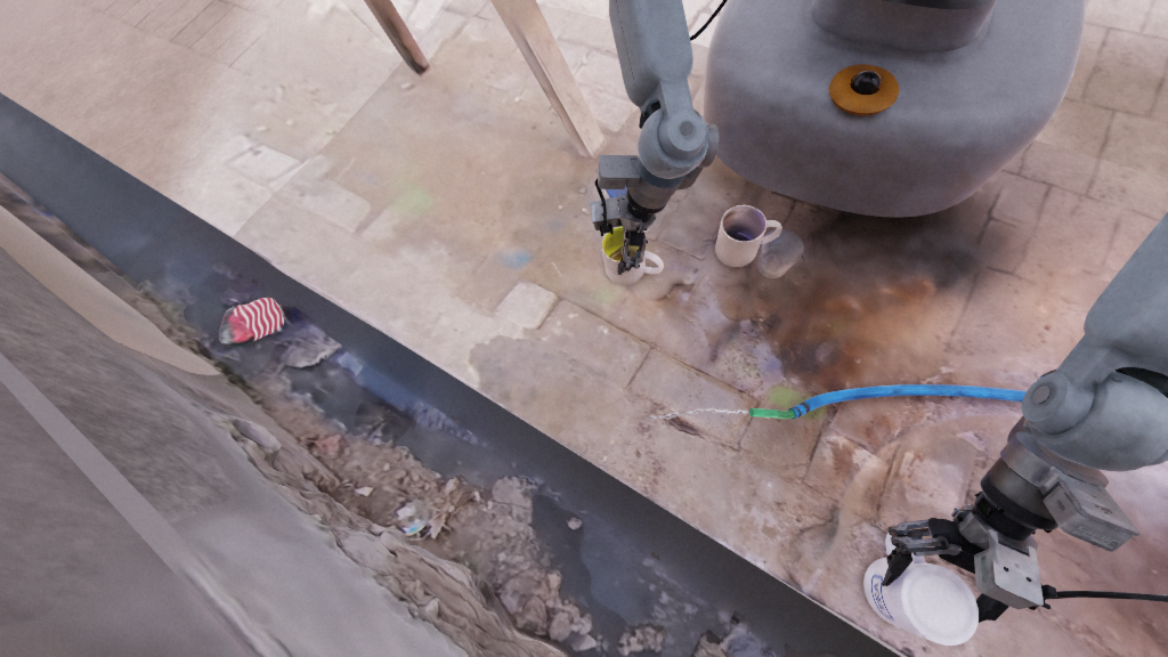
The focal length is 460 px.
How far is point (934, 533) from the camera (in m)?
0.52
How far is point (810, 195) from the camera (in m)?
0.84
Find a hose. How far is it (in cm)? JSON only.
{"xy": [870, 392], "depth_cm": 77.4}
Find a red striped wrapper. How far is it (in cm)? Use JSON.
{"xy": [250, 327], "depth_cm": 141.8}
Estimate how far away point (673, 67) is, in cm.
58.5
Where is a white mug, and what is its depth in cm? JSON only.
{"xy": [926, 587], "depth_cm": 55.0}
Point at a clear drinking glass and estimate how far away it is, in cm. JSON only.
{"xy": [784, 252], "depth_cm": 89.7}
